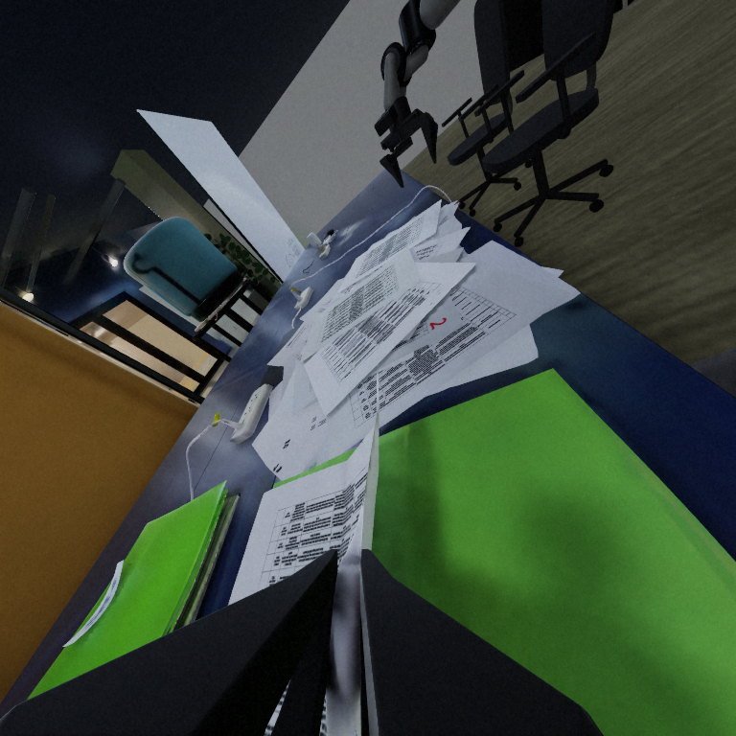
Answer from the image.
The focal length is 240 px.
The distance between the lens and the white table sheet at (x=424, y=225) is 628 millimetres.
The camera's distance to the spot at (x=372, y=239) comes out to 941 millimetres.
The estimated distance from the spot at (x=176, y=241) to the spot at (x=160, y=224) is 99 millimetres.
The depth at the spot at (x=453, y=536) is 176 millimetres.
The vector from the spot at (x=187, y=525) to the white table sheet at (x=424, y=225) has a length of 798 millimetres.
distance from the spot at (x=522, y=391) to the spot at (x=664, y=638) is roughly 143 millimetres
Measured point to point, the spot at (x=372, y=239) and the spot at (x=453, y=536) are 990 millimetres apart.
